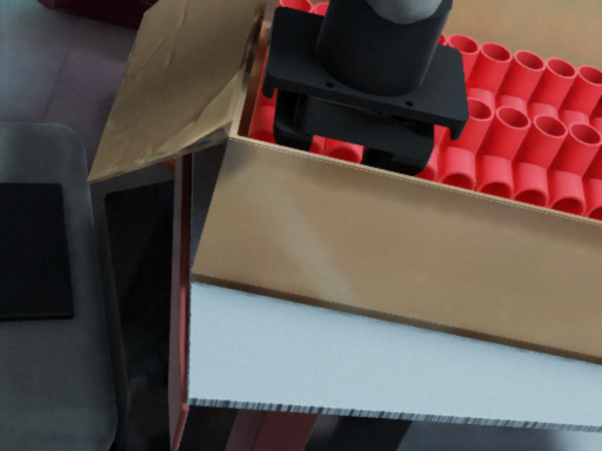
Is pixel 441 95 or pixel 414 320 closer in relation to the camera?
pixel 441 95

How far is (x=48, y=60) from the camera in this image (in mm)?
1617

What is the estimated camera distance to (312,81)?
0.470m

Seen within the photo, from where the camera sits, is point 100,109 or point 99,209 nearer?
point 99,209

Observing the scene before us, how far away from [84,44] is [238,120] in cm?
127.8

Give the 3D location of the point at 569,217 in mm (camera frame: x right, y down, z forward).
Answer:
(131, -4, 477)

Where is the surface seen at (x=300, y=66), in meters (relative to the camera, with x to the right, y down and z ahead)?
(0.000, -0.077, 0.477)

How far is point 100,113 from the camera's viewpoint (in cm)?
155.4

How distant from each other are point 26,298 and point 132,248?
0.396 ft

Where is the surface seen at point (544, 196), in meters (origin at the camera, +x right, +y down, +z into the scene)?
(0.155, -0.018, 0.623)

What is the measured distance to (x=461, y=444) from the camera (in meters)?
1.261

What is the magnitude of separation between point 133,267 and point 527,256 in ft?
2.005

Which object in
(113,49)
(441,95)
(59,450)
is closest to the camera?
(441,95)

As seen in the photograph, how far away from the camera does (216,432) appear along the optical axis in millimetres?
998

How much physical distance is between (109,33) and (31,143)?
57.4 centimetres

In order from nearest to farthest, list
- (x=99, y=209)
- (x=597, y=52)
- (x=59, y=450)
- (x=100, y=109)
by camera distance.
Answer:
(x=597, y=52) → (x=59, y=450) → (x=99, y=209) → (x=100, y=109)

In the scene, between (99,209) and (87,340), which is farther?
(99,209)

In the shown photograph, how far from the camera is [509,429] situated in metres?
1.297

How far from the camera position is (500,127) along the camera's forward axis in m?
0.612

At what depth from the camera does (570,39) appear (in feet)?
2.348

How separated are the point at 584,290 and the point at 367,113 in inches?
5.86

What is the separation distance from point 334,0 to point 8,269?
67.3 cm

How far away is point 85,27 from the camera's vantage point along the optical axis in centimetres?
170.4
